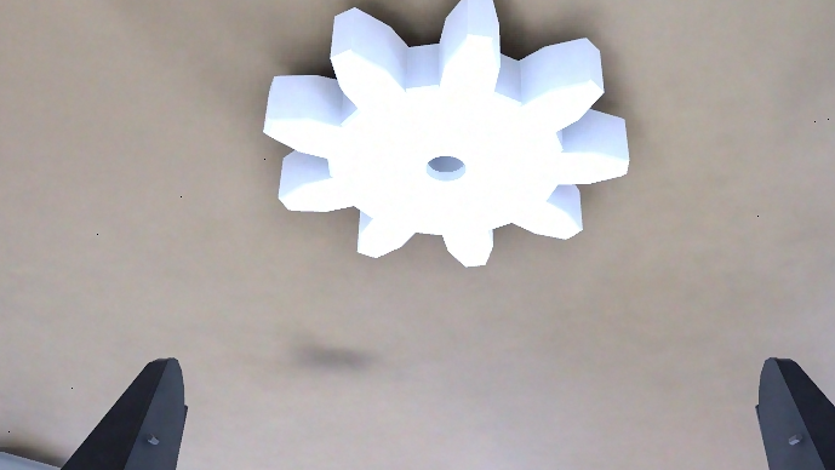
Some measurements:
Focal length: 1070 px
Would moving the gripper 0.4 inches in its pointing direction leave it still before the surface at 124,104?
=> yes
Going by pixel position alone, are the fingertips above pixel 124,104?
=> no
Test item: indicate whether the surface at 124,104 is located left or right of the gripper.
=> left
